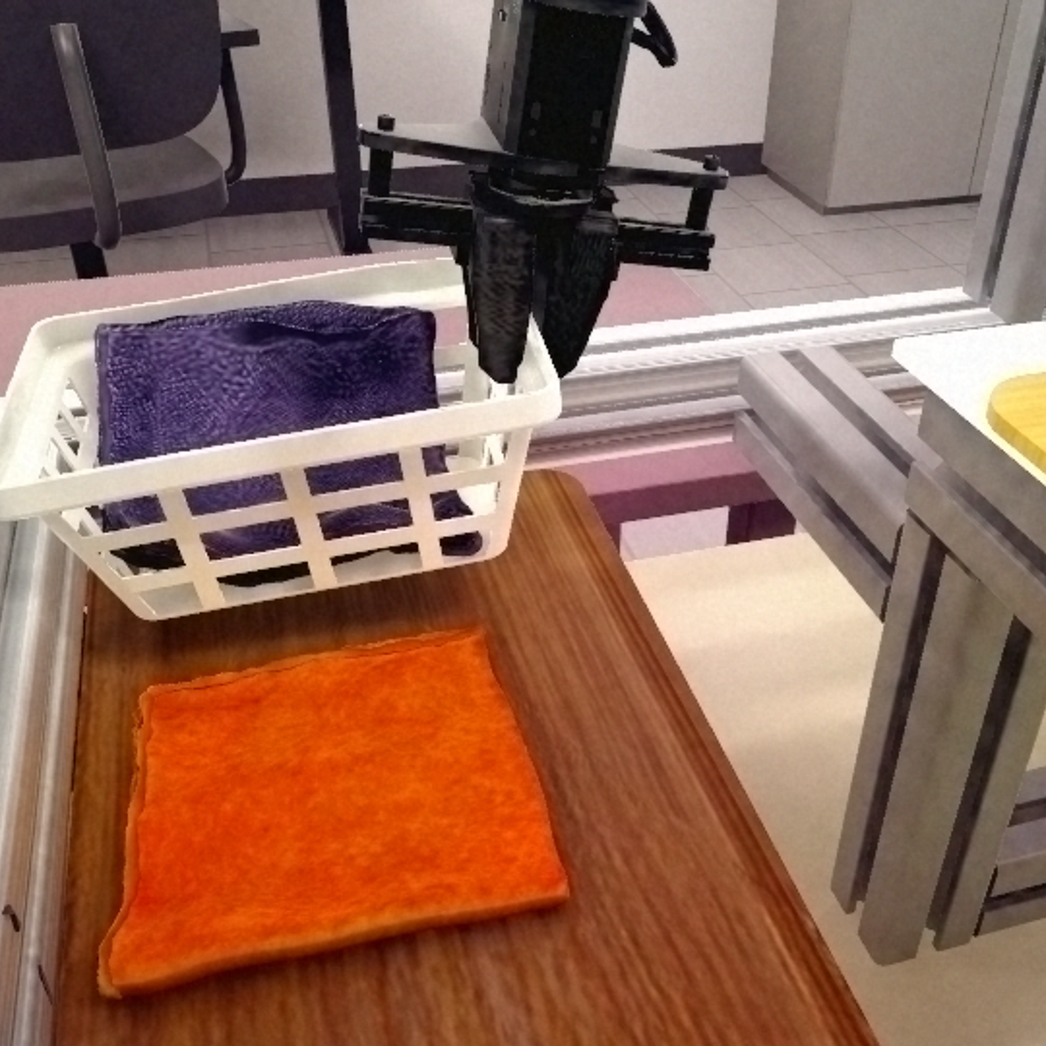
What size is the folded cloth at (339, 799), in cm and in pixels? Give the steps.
True span ≈ 10.1 cm
Opposite edges: (124, 846), (530, 758)
Span in pixels = √((530 − 124)² + (846 − 758)²) = 415 px
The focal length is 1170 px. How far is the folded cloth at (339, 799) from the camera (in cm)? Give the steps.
Distance = focal length × true span ÷ span in pixels = 1170 × 10.1 ÷ 415 = 28.5 cm
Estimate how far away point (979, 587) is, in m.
0.319
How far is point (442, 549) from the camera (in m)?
0.339
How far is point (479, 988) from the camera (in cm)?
25.8
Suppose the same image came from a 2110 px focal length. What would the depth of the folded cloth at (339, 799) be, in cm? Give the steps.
Distance = focal length × true span ÷ span in pixels = 2110 × 10.1 ÷ 415 = 51.4 cm
